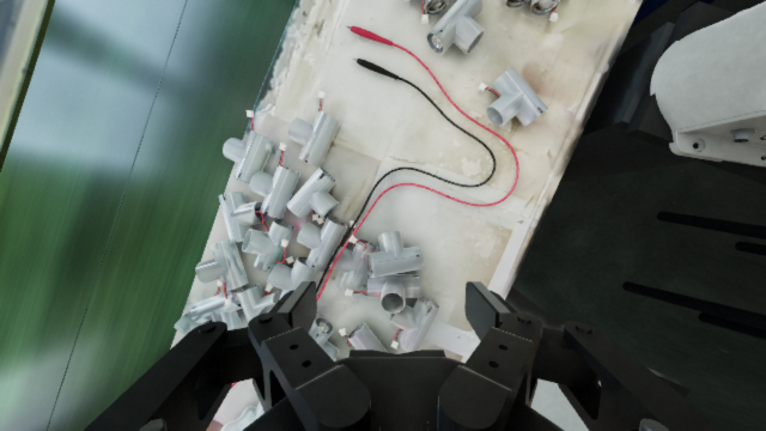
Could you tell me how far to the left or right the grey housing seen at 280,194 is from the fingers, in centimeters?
Left: 15.1 centimetres
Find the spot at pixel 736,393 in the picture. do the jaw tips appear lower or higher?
Higher
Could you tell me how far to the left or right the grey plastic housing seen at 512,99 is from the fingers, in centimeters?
Right: 16.3 centimetres
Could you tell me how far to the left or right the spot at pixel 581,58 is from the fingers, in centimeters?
Right: 26.9 centimetres
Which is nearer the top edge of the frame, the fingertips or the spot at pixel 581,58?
The spot at pixel 581,58
